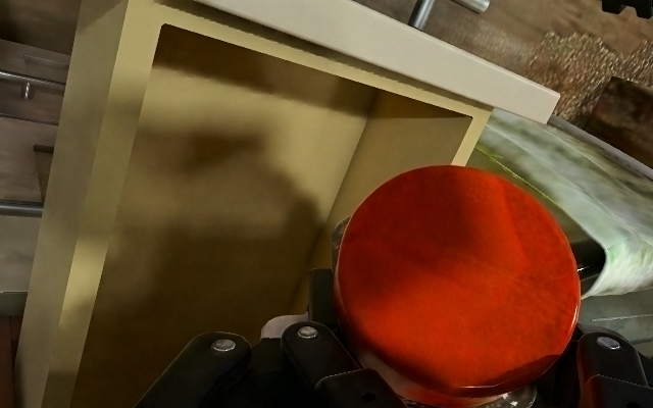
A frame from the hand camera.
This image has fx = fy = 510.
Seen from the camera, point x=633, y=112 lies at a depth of 1.65 m.
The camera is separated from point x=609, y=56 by 1.65 m.
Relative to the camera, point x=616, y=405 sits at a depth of 0.09 m.
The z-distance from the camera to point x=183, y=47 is 0.24 m.
